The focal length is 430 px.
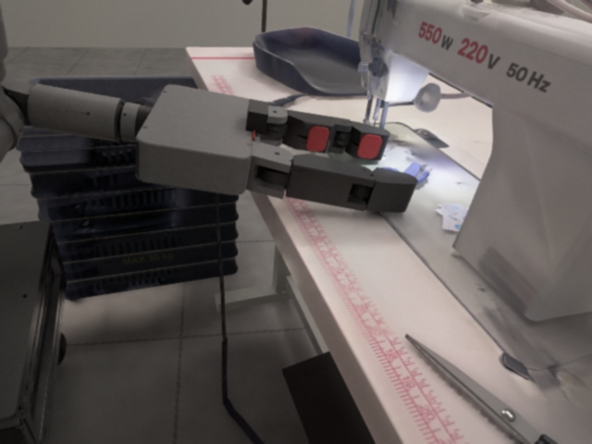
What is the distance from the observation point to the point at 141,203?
1251 mm

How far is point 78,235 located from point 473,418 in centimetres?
120.7

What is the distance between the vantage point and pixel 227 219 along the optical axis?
54.35 inches

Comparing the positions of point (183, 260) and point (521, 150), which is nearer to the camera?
point (521, 150)

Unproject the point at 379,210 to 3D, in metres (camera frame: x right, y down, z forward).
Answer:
(0.093, -0.013, 0.482)

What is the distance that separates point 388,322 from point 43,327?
2.799 ft

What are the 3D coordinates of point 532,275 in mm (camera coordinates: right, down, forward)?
(196, 44, 358)

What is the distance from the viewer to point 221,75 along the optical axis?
2.889 feet

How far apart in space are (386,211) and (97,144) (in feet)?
2.92

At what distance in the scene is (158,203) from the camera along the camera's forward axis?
49.92 inches

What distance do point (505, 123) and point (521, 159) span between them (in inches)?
1.40

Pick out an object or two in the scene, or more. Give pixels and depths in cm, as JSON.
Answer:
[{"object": "dark strap", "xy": [252, 434], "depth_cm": 104.8}]

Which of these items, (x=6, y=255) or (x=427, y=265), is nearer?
(x=427, y=265)

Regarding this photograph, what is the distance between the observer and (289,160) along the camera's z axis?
452 millimetres

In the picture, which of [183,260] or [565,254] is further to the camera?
[183,260]

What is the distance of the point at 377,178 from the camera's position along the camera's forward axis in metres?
0.47

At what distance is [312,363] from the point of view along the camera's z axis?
3.613 ft

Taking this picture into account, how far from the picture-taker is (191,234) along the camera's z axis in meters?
1.37
